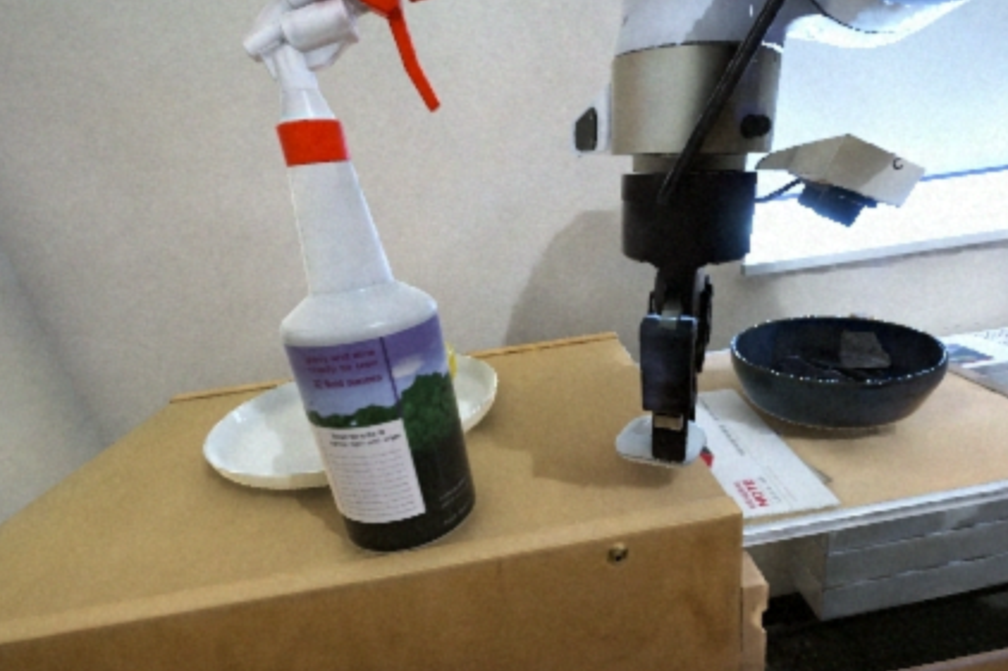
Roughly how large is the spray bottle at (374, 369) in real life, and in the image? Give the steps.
Actual span ~ 22.4 cm
Edges: (306, 165), (432, 543)
Span in the image = sqrt((432 - 306)**2 + (543 - 165)**2) = 398 px
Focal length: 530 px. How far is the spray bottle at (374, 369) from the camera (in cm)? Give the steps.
Depth = focal length * actual span / span in the image = 530 * 22.4 / 398 = 29.8 cm
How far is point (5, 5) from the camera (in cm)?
56.6
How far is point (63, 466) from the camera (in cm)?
68.1
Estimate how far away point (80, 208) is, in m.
0.642
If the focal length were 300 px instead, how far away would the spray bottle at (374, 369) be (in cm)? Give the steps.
Depth = focal length * actual span / span in the image = 300 * 22.4 / 398 = 16.9 cm
